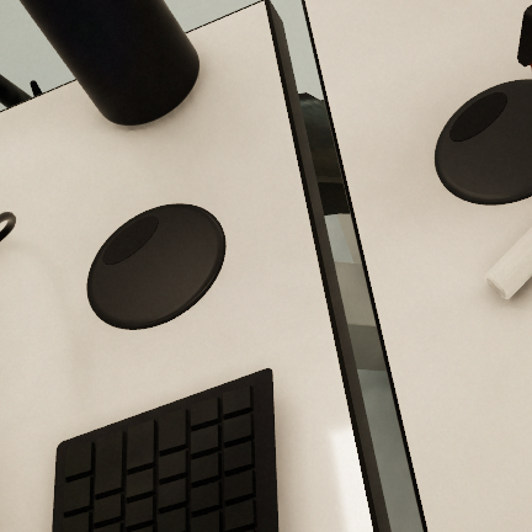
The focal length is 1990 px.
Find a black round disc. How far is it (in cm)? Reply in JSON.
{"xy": [137, 276], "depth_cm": 117.0}
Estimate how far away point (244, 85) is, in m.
1.237
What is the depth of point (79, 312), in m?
1.176
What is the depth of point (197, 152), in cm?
121.8
